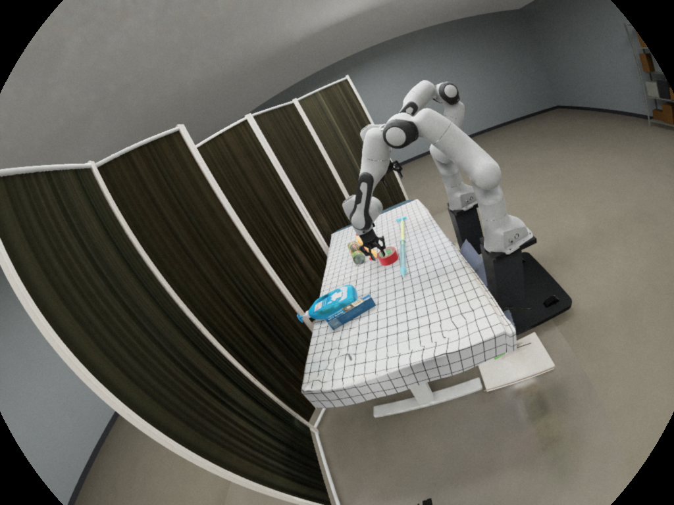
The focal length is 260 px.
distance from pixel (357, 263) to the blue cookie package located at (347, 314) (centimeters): 42.2
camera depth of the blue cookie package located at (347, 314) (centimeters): 101.1
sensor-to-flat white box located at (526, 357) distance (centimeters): 98.6
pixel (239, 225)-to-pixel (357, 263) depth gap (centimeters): 19.6
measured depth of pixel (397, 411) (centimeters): 115.2
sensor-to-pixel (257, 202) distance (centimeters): 169.6
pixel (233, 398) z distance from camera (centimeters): 80.8
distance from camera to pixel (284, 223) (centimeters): 181.0
